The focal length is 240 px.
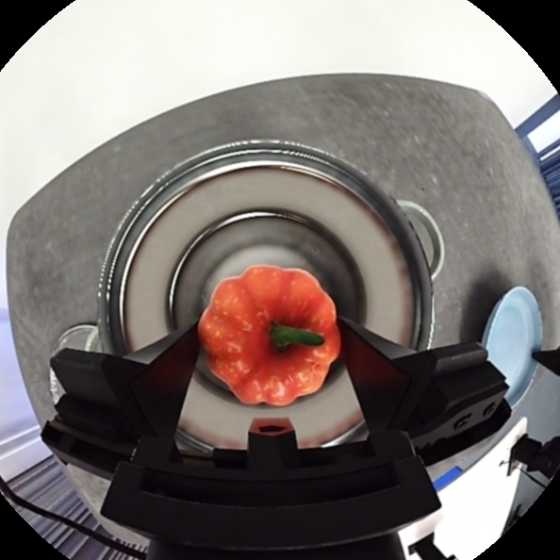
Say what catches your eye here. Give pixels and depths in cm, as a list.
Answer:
- pumpkin [259,342]: 10.9 cm

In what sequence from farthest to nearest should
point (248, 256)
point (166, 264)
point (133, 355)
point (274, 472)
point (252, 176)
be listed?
point (248, 256), point (166, 264), point (252, 176), point (133, 355), point (274, 472)

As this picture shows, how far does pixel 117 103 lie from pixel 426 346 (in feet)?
1.606

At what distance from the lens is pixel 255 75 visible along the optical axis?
30.1cm

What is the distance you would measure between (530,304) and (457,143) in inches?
12.86

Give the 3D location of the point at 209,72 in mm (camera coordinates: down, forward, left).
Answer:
(-331, 261, 107)

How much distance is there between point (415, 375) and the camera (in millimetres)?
64

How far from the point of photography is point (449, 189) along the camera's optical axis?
11.97 inches

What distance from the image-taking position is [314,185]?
0.170 metres

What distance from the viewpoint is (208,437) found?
5.28 inches

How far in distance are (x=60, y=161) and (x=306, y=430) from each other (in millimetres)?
550

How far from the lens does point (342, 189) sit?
0.159 metres

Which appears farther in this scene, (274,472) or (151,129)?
(151,129)

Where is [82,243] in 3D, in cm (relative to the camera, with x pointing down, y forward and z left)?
(-5.6, 26.8, 29.9)

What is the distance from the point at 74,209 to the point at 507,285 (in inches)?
30.19

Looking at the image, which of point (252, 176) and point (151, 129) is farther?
point (151, 129)

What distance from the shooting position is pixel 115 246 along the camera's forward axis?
139mm

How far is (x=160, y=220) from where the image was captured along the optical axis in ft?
0.511
